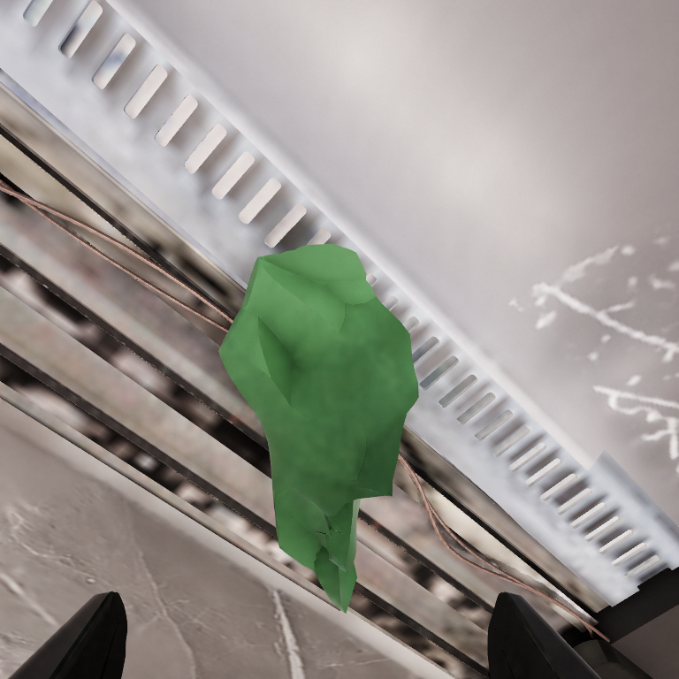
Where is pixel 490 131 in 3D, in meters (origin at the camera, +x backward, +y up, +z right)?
(-0.154, 0.061, 0.044)

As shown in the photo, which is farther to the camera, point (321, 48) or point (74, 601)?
point (74, 601)

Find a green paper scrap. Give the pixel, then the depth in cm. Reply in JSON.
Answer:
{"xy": [308, 339], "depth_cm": 14.9}

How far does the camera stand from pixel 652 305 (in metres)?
0.180

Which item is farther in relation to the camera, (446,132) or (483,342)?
(483,342)

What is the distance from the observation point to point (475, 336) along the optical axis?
182 mm

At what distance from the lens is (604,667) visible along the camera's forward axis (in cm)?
22.5

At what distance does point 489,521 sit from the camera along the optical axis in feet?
0.715

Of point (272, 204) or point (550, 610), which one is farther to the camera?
point (550, 610)

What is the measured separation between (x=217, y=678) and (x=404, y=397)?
213 millimetres

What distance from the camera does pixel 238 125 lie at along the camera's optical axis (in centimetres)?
15.0

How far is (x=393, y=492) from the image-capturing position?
0.685 ft

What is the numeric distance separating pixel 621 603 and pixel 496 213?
0.194m

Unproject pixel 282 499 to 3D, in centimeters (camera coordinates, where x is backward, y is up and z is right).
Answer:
(-15.6, -4.7, -1.7)

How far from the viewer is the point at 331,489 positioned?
5.25 inches

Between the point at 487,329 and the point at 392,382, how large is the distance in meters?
0.069

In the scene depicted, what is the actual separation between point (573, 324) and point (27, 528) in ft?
0.726

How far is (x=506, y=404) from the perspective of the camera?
0.640 feet
